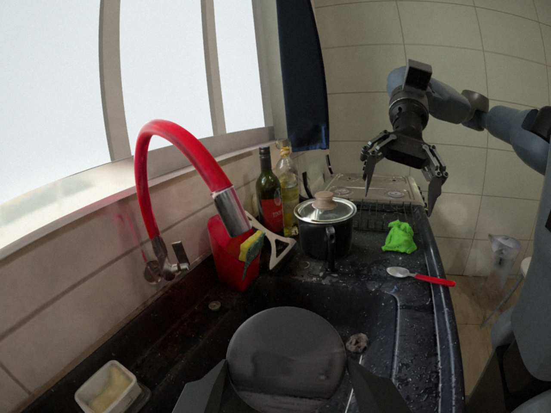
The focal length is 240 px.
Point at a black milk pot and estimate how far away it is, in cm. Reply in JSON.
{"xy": [333, 238], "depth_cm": 55.5}
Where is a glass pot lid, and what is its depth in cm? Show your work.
Pixel: (340, 206)
Edge pixels: (295, 207), (356, 207)
Size in pixels = 356 - 295 = 61 px
True size: about 17.1 cm
Distance from the camera = focal length * true size / size in pixels = 240 * 17.1 / 61 = 67.3 cm
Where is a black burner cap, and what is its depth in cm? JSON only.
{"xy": [305, 365], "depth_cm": 11.3}
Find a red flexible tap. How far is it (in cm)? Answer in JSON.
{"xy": [228, 208], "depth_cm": 22.4}
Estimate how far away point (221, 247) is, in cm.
49.9
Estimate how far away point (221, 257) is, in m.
0.52
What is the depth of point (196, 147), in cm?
22.6
